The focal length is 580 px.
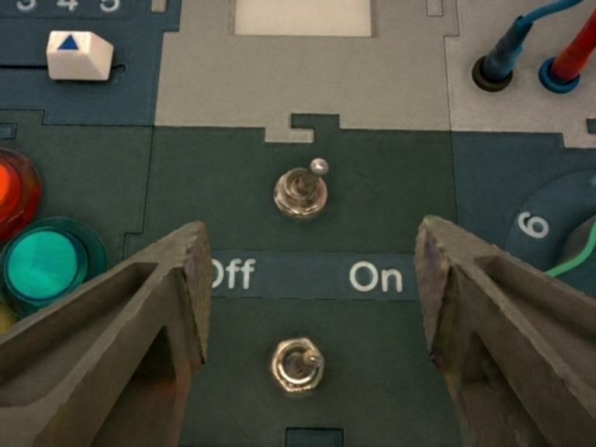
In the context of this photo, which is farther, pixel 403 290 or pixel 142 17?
pixel 142 17

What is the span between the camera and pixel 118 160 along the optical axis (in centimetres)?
18.9

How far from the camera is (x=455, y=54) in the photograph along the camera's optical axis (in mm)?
202

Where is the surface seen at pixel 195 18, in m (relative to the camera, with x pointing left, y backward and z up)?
(0.037, -0.206, 0.074)

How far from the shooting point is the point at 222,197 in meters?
0.186

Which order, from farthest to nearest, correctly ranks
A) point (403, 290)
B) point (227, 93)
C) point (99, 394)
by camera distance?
point (227, 93) → point (403, 290) → point (99, 394)

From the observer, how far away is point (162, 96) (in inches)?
7.74

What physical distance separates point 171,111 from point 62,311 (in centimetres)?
12.8

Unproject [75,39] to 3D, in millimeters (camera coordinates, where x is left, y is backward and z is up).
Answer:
(72, -186, 60)

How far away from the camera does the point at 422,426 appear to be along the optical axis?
0.165 meters

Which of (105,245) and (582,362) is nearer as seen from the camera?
(582,362)

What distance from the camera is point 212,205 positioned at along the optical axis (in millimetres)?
185

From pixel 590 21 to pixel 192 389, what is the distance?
161mm

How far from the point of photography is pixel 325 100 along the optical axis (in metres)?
0.197

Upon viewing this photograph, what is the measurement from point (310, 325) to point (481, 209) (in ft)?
0.219

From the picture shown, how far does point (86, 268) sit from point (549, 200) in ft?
0.483

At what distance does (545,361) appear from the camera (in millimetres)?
63
